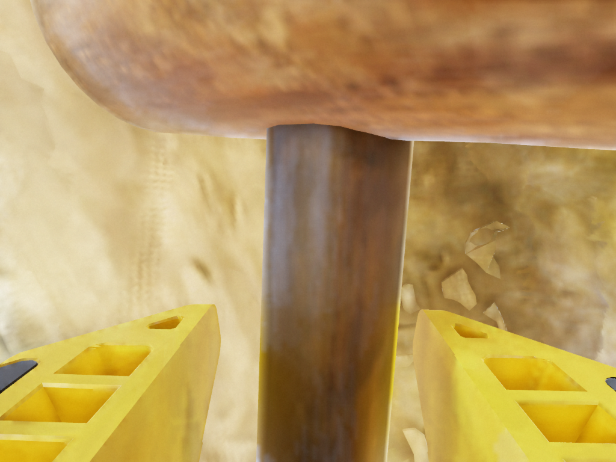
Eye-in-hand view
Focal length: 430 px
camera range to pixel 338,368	67 mm.
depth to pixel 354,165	61 mm.
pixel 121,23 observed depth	64 mm.
